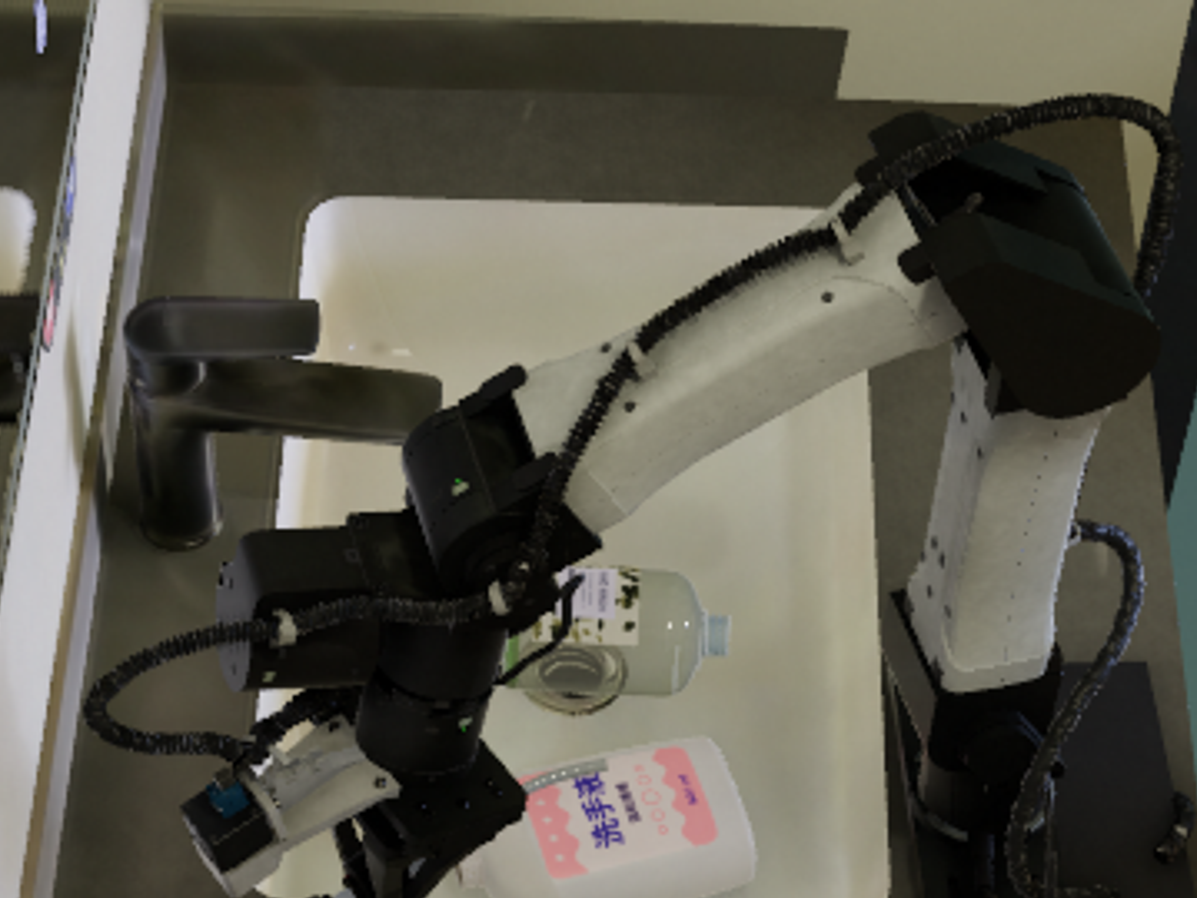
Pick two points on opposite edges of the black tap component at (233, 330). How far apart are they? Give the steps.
Actual size ≈ 10.2 cm
Edges: (123, 330), (321, 330)
Size in pixels = 321 − 123 = 198 px
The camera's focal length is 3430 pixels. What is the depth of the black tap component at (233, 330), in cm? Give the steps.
Depth = focal length × actual size ÷ size in pixels = 3430 × 10.2 ÷ 198 = 176.7 cm
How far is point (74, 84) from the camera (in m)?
1.621
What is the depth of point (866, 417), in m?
1.925
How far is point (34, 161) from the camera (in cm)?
150.7
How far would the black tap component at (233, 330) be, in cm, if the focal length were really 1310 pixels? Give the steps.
Depth = focal length × actual size ÷ size in pixels = 1310 × 10.2 ÷ 198 = 67.5 cm
